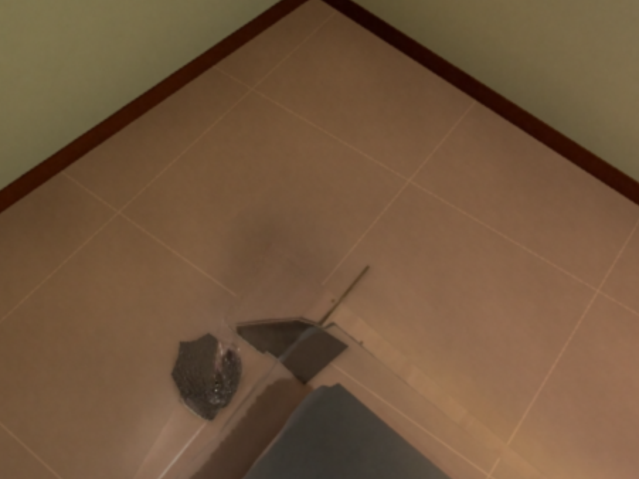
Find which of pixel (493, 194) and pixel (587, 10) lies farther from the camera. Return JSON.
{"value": "pixel (493, 194)"}
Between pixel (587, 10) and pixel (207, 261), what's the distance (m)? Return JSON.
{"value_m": 1.54}
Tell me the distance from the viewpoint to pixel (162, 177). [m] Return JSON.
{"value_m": 2.46}
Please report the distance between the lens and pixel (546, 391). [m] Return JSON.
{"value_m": 2.06}
